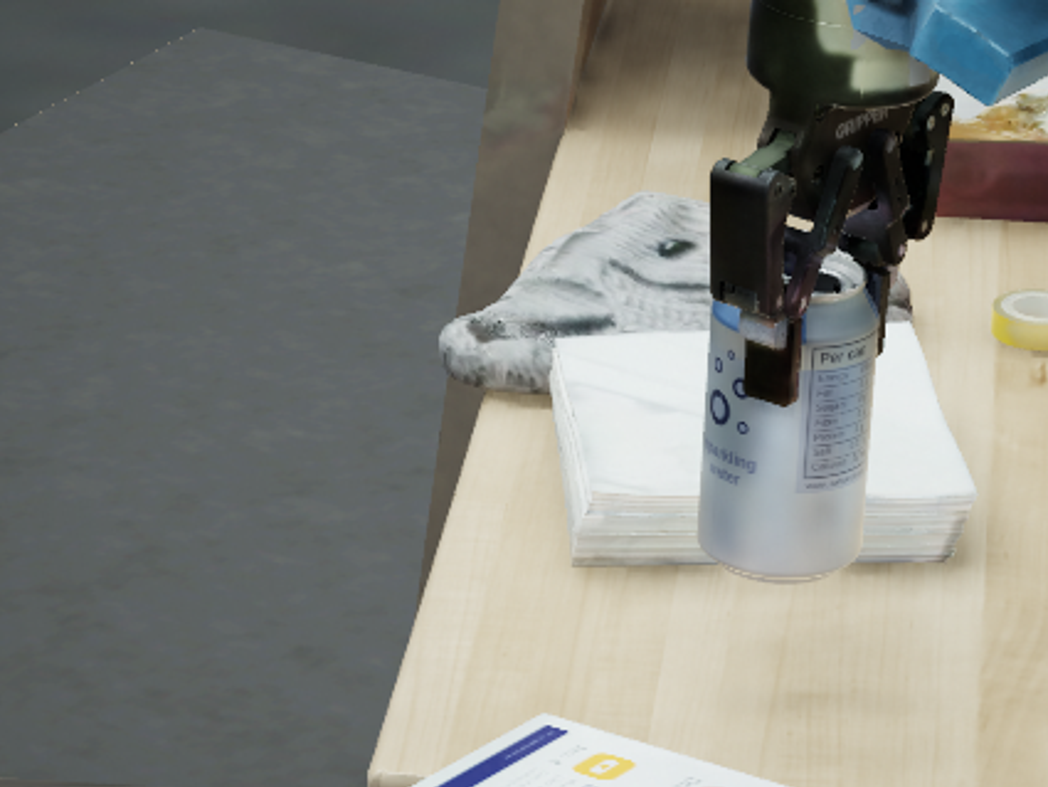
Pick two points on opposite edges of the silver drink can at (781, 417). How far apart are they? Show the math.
True span ~ 6.4 cm
Opposite edges: (705, 411), (869, 424)
Span in the image = sqrt((869 - 705)**2 + (424 - 411)**2) = 165 px
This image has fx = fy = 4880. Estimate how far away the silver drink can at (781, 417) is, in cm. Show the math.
Distance from the camera = focal length * true span / span in the image = 4880 * 6.4 / 165 = 189.3 cm
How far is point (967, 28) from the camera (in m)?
1.755
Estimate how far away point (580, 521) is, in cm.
207.4
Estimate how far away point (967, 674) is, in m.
2.009
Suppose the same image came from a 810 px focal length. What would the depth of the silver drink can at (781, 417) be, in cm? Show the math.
Distance from the camera = focal length * true span / span in the image = 810 * 6.4 / 165 = 31.4 cm
